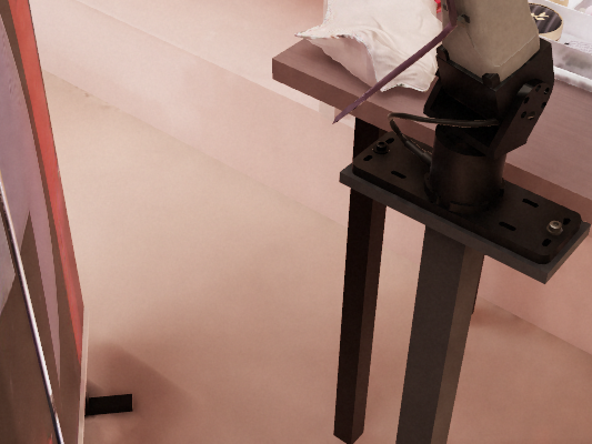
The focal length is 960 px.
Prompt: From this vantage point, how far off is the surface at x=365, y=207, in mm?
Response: 1221 mm

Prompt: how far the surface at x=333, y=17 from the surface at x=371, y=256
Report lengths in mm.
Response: 368 mm

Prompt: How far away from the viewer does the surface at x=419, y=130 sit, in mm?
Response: 960 mm

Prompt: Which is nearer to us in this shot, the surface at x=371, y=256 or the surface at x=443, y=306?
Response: the surface at x=443, y=306

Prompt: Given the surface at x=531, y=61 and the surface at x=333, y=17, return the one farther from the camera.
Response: the surface at x=333, y=17

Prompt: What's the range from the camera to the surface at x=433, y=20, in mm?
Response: 1048 mm

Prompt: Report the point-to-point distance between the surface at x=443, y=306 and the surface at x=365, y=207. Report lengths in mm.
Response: 339 mm

